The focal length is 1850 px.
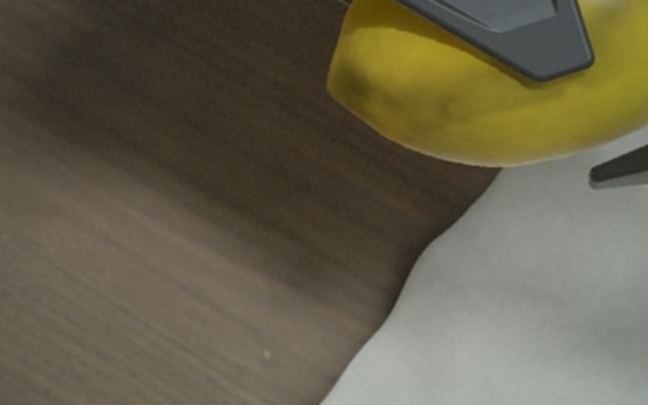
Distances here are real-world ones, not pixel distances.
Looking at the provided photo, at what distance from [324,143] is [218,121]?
33mm

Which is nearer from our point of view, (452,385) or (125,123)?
(452,385)

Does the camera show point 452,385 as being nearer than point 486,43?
No

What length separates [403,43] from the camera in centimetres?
36.9

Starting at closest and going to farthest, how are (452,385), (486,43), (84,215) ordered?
1. (486,43)
2. (452,385)
3. (84,215)

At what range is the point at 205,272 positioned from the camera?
535mm

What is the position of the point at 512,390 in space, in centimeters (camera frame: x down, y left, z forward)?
(5.1, -5.1, 50.3)

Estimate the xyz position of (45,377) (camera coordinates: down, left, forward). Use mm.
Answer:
(50, 80, 534)

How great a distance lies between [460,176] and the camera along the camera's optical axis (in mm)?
531

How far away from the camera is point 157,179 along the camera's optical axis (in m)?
0.543

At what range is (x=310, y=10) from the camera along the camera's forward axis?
0.548 meters

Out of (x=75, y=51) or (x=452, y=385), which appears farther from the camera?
(x=75, y=51)

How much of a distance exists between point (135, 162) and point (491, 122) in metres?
0.198

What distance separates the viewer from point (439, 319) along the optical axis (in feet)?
1.668

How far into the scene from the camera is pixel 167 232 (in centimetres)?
53.9

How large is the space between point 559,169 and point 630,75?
0.161m

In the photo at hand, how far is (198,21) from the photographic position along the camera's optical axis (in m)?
0.552

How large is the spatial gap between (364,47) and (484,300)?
0.147 metres

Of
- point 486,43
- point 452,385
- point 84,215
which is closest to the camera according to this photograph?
point 486,43

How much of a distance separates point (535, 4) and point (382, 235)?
0.182 m

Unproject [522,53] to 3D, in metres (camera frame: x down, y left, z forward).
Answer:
(-0.029, -0.038, 0.357)

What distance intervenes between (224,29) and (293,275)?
78 mm

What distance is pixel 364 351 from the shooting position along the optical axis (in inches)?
20.34
